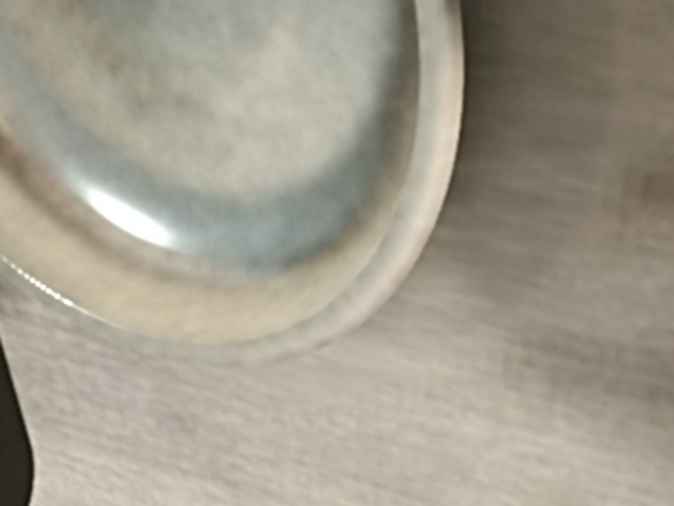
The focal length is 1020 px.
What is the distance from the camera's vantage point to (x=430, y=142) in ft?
0.57

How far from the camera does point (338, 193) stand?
0.744ft

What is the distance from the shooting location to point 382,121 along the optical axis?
212 millimetres

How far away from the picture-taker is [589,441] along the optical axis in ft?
0.74

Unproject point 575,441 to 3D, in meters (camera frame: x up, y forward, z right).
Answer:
(-0.043, 0.228, 0.055)

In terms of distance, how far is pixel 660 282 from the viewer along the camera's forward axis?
19.7 cm

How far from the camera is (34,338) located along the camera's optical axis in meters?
0.32

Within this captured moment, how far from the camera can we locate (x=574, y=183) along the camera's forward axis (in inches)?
7.80

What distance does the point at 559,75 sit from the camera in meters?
0.19

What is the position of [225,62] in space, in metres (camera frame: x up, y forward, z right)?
(0.041, 0.229, -0.023)

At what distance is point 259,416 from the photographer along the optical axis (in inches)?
11.14
